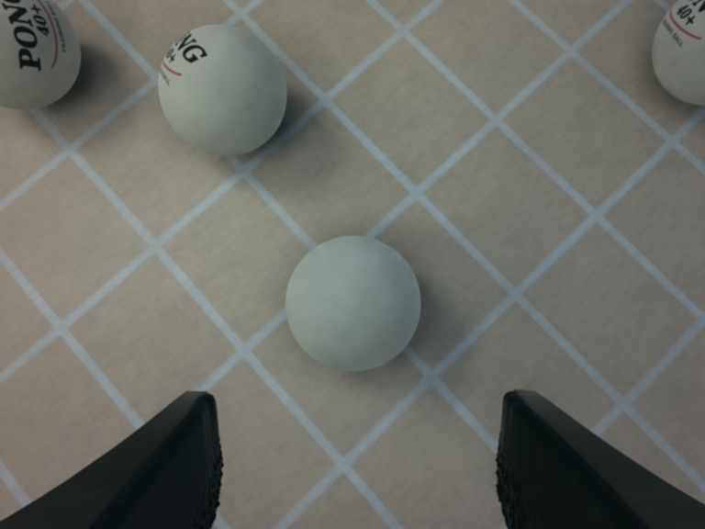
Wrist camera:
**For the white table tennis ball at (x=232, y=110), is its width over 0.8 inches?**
Yes.

